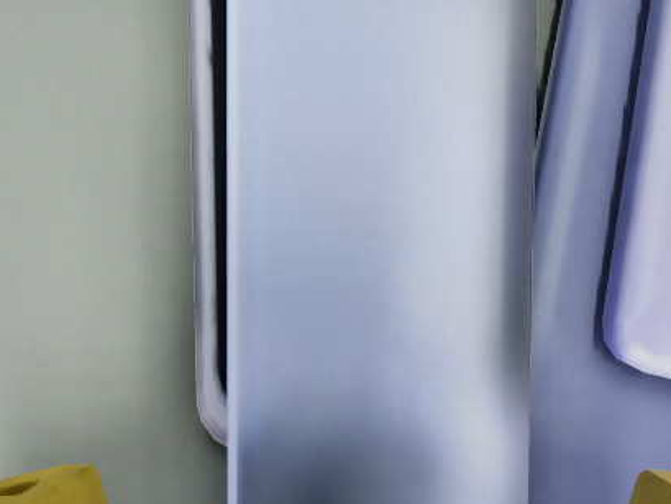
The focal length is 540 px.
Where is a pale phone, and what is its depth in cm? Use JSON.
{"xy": [384, 96], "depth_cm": 11.2}
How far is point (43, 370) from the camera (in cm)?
14.7
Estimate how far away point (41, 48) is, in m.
0.134
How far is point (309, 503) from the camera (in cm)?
12.7
